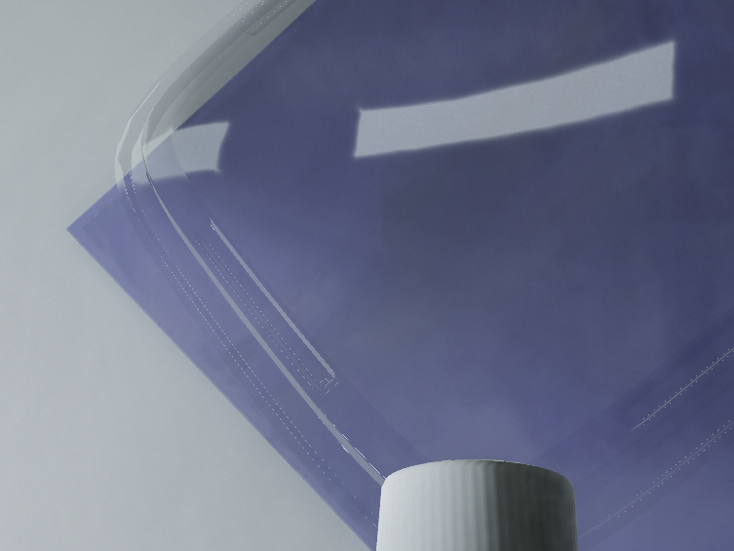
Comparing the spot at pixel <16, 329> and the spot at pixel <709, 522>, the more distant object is the spot at pixel <16, 329>.
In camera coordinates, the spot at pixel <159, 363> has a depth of 19.8 centimetres.
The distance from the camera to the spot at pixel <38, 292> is 20.7 centimetres.
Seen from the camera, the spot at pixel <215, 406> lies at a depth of 19.4 centimetres.
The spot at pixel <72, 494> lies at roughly 19.2 centimetres from the camera.
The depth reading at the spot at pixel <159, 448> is 19.2 centimetres.
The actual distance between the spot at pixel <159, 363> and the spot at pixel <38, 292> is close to 3.4 centimetres.
